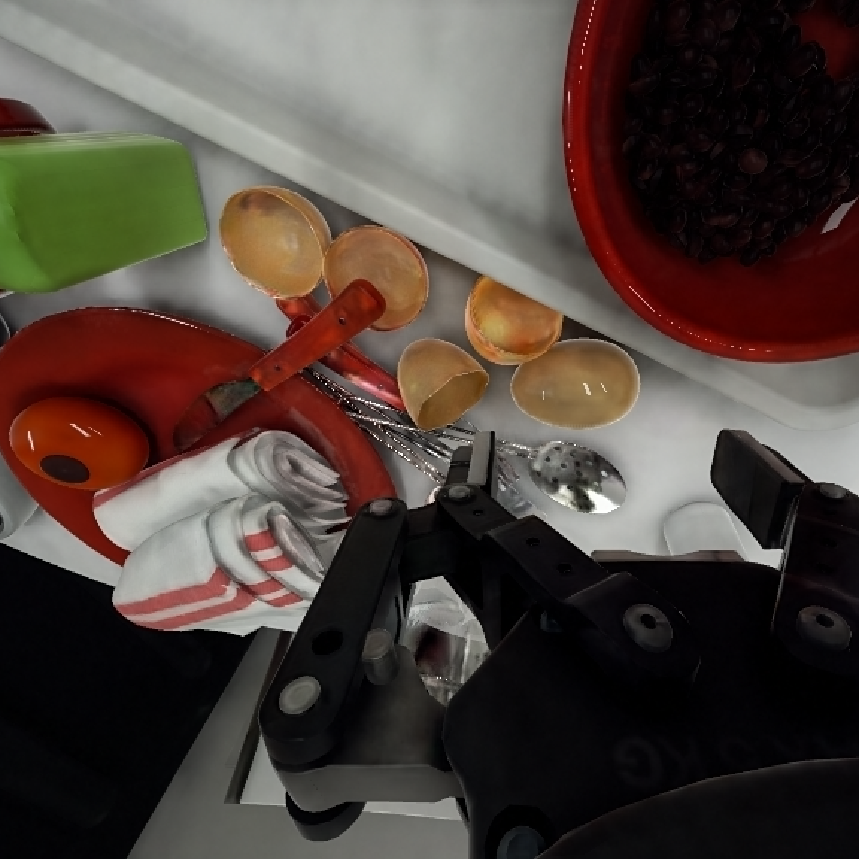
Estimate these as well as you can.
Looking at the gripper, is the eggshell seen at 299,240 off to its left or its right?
left

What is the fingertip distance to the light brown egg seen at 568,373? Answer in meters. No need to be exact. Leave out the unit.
0.05

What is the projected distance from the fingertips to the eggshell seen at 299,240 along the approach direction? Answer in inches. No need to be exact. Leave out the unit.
3

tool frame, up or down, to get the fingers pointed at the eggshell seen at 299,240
up

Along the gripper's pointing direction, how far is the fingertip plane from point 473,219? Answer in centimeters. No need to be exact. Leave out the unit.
6

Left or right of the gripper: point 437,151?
left

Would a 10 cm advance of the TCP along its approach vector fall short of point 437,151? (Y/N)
N

